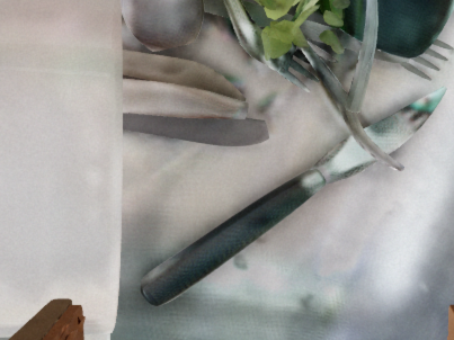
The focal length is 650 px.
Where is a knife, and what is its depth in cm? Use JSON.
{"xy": [208, 258], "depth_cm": 31.6}
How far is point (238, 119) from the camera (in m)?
0.305
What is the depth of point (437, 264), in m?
0.343
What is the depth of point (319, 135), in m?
0.324
